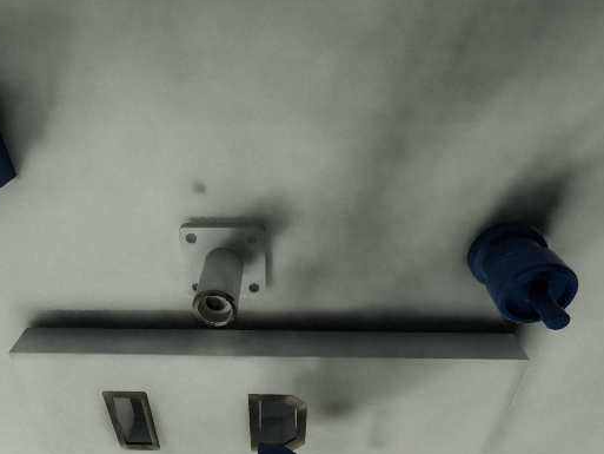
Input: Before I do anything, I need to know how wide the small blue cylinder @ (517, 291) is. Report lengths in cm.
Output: 1.3 centimetres
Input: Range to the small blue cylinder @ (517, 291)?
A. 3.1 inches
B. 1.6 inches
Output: A.
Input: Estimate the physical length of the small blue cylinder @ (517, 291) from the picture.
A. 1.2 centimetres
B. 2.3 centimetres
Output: B.
